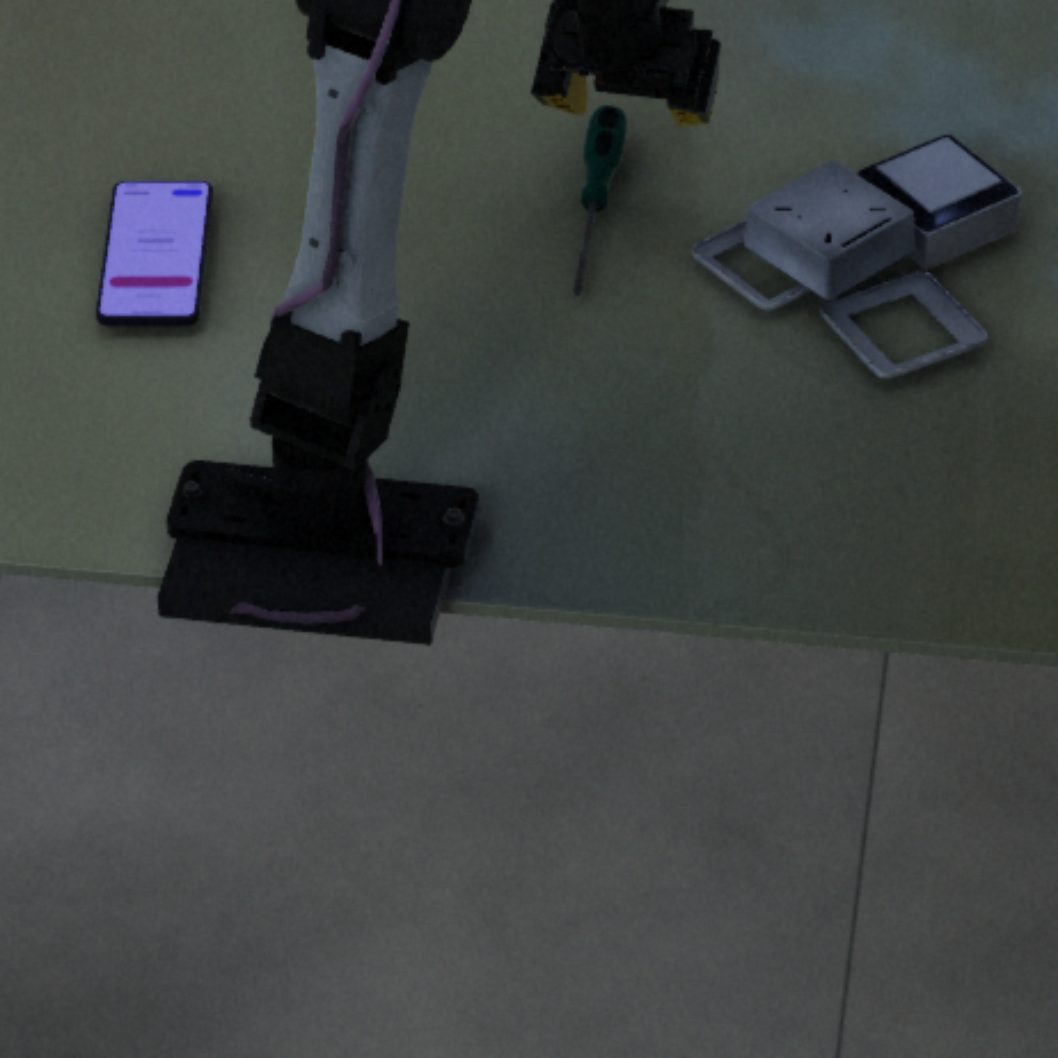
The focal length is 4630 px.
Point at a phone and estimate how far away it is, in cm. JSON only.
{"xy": [154, 287], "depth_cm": 325.1}
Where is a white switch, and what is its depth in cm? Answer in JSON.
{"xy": [958, 191], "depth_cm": 324.1}
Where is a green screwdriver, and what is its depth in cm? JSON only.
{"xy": [614, 131], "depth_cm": 334.1}
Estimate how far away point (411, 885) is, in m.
3.87
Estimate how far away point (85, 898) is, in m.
3.88
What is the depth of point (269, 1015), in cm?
376.7
